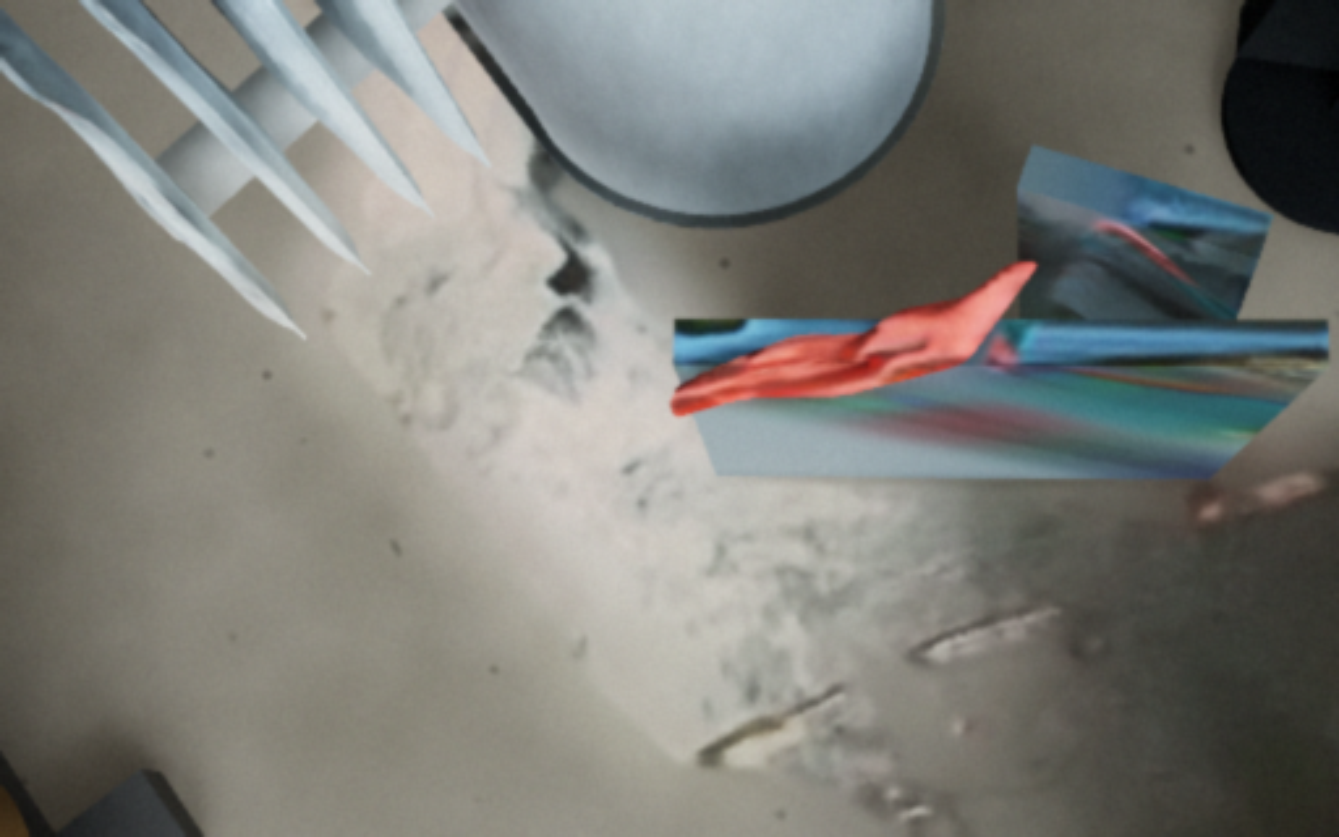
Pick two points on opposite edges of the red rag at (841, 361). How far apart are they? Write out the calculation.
Physical size ≈ 20.3 cm
Endpoints: (677, 415), (1006, 307)
Size in the image = √((1006 − 677)² + (415 − 307)²) = 346 px
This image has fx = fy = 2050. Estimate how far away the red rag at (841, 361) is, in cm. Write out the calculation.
Distance = focal length × physical size ÷ size in the image = 2050 × 20.3 ÷ 346 = 120.3 cm
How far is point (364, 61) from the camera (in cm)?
124.8
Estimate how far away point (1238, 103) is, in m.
1.63
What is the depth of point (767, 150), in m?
1.38
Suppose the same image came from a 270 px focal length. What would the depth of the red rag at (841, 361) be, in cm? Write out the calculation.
Distance = focal length × physical size ÷ size in the image = 270 × 20.3 ÷ 346 = 15.8 cm
